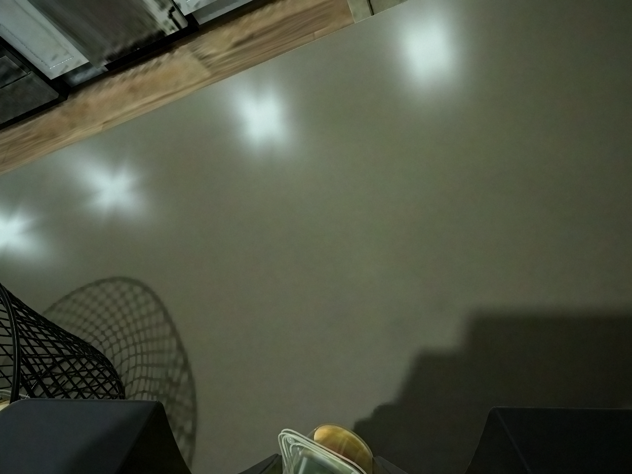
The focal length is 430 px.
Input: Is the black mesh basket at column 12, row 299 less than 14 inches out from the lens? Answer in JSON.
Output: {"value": true}
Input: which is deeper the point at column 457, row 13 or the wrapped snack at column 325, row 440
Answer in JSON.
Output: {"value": "point at column 457, row 13"}
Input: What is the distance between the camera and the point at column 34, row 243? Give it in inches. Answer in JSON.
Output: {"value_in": 15.6}
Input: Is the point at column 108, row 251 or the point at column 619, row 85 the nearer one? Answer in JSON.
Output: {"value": "point at column 619, row 85"}
